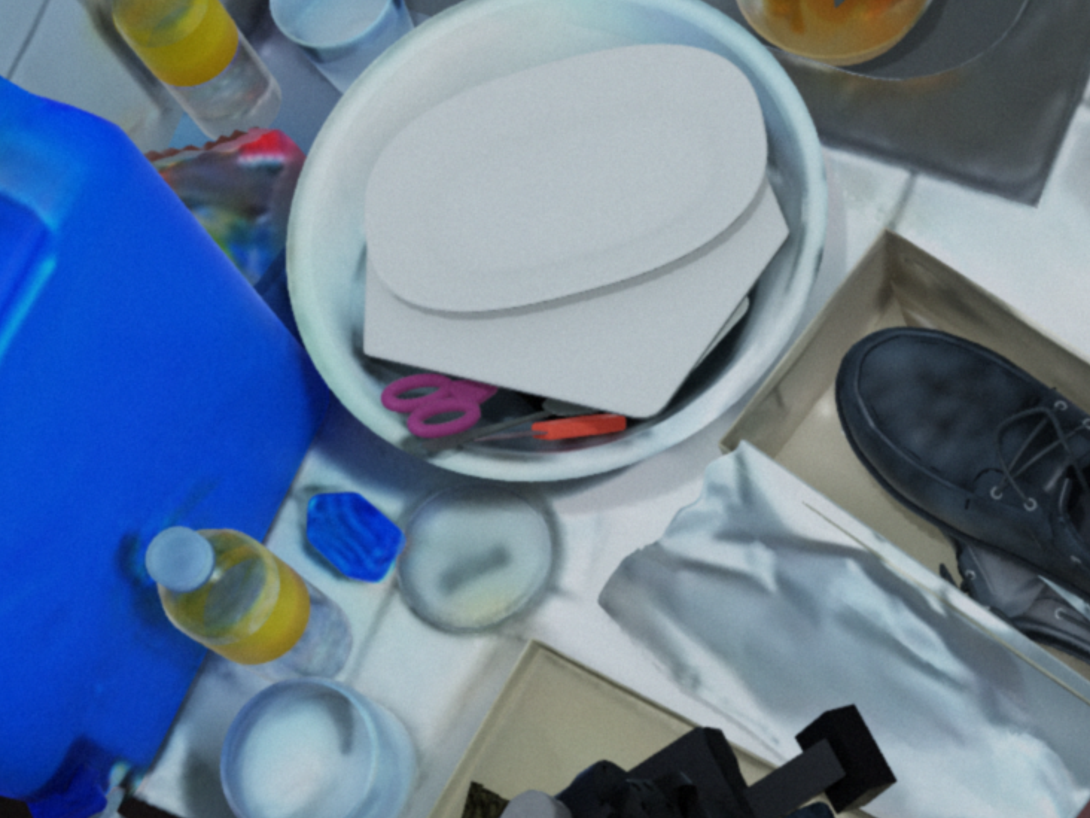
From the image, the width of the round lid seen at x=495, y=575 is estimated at 0.3 feet.
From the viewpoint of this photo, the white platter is 4.2 feet away.
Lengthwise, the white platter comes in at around 0.8 feet.
